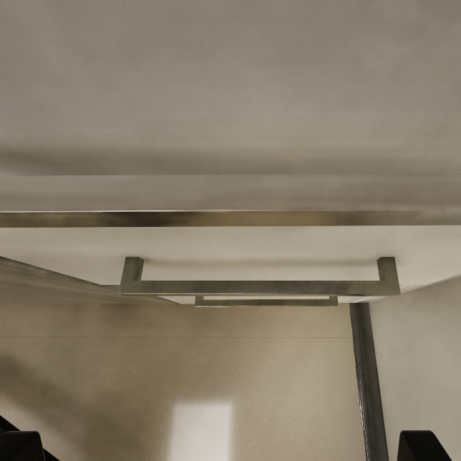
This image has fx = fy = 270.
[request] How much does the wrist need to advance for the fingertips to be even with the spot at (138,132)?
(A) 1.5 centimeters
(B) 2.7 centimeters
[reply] B
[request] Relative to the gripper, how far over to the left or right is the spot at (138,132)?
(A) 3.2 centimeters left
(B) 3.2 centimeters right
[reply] A
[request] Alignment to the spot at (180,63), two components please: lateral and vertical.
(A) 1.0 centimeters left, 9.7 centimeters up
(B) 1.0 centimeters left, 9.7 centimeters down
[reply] A
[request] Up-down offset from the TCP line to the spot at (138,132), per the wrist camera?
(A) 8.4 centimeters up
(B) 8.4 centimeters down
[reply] A
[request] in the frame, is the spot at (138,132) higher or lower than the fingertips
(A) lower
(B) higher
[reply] B
